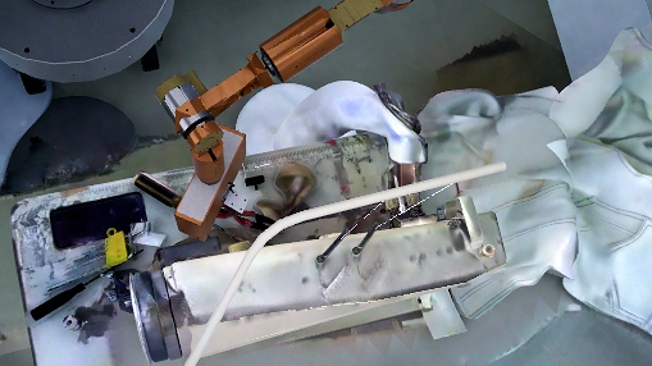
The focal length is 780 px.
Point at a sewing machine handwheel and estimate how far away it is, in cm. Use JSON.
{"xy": [156, 342], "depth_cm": 103.6}
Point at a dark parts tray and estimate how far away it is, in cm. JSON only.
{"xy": [101, 211], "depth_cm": 132.5}
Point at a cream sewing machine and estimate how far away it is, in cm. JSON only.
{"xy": [399, 266], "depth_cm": 107.8}
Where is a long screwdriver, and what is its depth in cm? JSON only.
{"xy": [171, 201], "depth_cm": 129.8}
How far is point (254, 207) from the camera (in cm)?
133.8
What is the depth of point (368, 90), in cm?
132.9
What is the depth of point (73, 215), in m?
1.32
